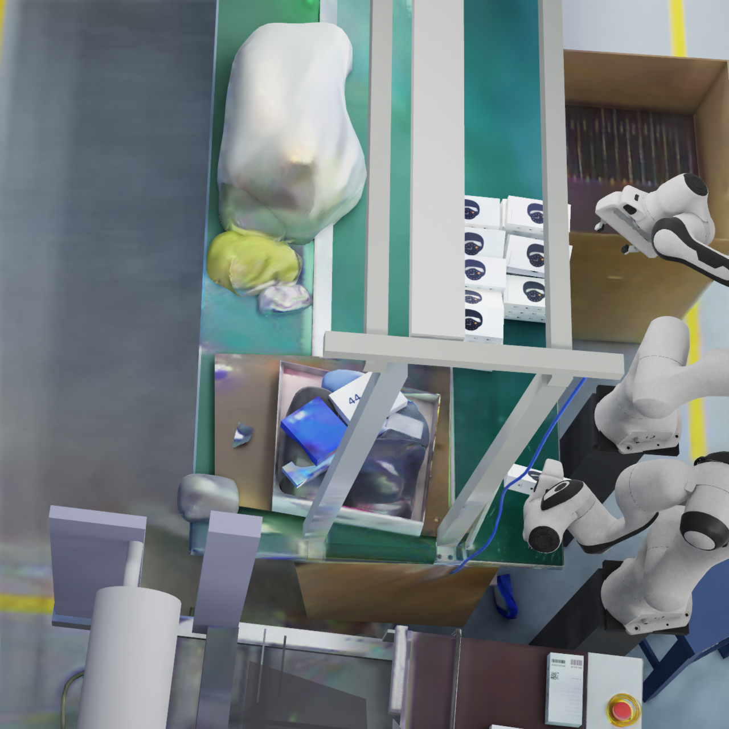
I need the width of the white product box seen at column 566, row 709. roughly 0.08 m
How long is the white product box seen at column 566, row 709 physically? roughly 0.17 m
What's the depth to the grey package seen at column 192, row 509? roughly 4.29 m
what is distance of the white product box seen at column 566, row 709 to the camera roughly 4.17 m
